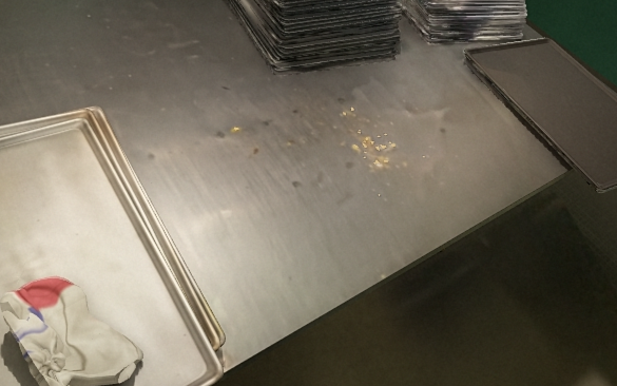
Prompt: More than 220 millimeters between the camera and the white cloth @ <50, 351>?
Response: Yes.

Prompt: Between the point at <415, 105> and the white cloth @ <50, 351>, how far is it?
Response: Just about 873 millimeters.

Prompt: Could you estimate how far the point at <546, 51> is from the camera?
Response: The depth is 1365 millimeters.

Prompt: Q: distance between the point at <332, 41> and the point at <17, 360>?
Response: Roughly 857 millimeters in a straight line.

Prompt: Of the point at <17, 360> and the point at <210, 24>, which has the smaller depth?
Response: The point at <17, 360>, by the look of it.

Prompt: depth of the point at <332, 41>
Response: Close to 1087 millimeters.

